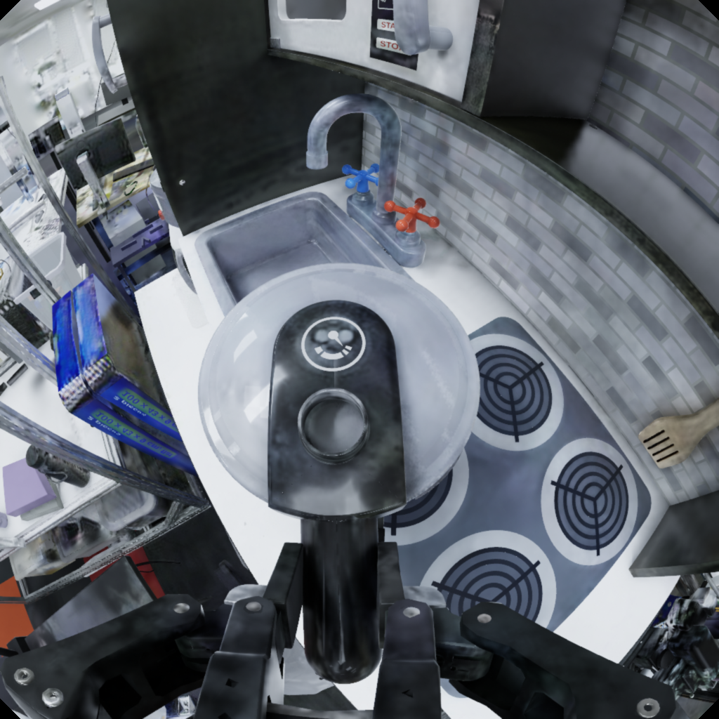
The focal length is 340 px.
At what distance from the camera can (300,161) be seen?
0.398 m

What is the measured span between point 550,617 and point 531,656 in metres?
0.229

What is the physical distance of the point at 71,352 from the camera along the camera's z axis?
0.721 metres

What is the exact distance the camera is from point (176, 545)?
1354 millimetres

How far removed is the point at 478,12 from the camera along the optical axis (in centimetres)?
8.6

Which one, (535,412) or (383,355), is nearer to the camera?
(383,355)

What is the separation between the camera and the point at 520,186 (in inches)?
9.96

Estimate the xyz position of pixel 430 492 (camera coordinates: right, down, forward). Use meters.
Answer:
(0.054, 0.101, 0.241)

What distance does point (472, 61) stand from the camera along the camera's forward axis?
0.355 ft

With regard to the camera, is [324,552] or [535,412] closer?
[324,552]

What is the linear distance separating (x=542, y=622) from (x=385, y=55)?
0.413 metres

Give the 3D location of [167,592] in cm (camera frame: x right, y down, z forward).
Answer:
(-95.2, 115.4, 122.2)

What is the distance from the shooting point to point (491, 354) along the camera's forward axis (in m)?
0.304

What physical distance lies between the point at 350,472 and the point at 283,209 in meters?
0.394

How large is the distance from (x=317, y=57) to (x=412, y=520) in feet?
1.231

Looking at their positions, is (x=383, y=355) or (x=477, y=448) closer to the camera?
(x=383, y=355)

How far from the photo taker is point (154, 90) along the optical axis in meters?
0.222
